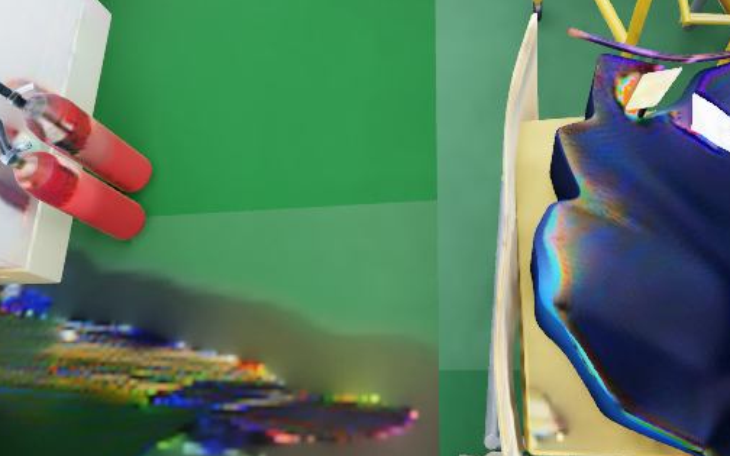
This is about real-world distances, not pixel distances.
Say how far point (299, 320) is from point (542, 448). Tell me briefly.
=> Best guess: 2.7 feet.
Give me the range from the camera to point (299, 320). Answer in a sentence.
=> The depth is 4.6 feet.
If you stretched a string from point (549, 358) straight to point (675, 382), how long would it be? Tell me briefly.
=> Approximately 0.5 feet.
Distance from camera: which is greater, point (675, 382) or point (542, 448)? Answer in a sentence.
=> My answer is point (542, 448).
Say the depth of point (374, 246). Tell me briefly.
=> 4.6 feet.
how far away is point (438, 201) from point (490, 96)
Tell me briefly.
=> approx 1.0 feet
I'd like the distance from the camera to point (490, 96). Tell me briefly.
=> Roughly 4.8 feet from the viewpoint.
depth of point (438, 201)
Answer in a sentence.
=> Point (438, 201) sits about 4.6 feet away.
